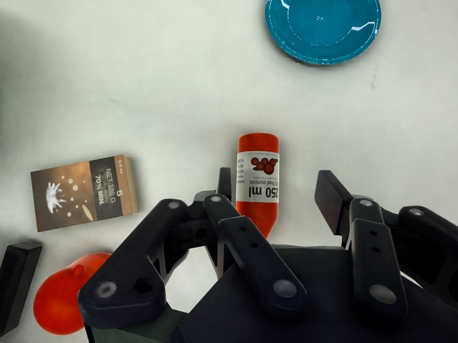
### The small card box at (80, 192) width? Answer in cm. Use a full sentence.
Width-wise, the small card box at (80, 192) comes in at 4.8 cm.

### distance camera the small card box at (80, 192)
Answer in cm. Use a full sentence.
The distance between the lens and the small card box at (80, 192) is 21.1 cm.

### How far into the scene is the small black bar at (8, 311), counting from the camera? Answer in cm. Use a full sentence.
Seen from the camera, the small black bar at (8, 311) lies at a depth of 20.3 cm.

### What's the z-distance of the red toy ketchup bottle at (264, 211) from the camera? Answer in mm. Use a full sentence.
Looking through the camera, the red toy ketchup bottle at (264, 211) is about 197 mm away.

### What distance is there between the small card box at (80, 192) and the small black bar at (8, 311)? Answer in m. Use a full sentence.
The actual distance between the small card box at (80, 192) and the small black bar at (8, 311) is close to 0.103 m.

